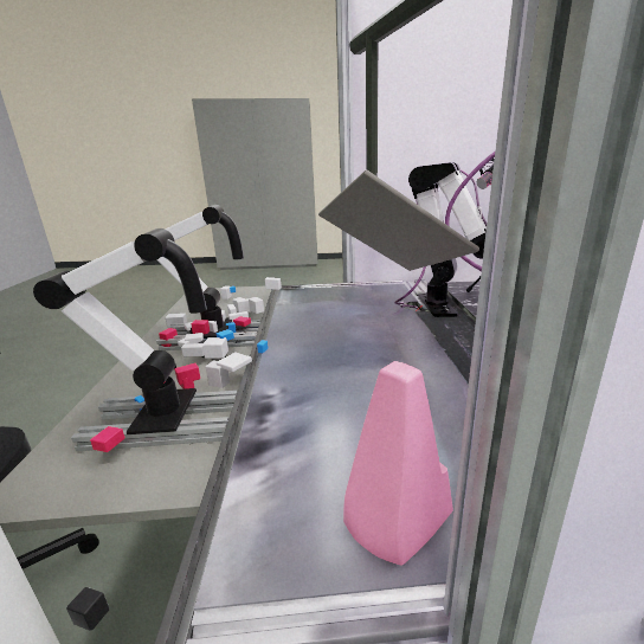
Where along the depth axis is the pink metronome seen at x=401, y=467, counting from the camera, in cm? Answer: It's about 41.0 centimetres away.
